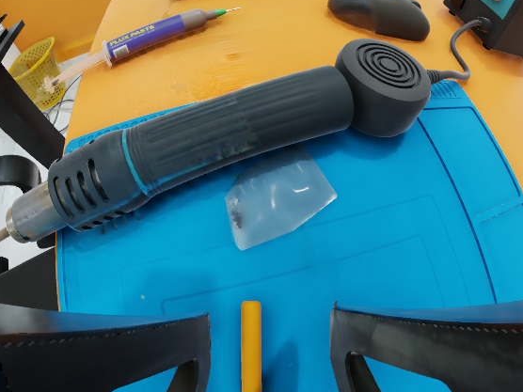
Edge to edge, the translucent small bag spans 0.053 metres.
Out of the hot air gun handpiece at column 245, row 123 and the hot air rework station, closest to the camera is the hot air gun handpiece.
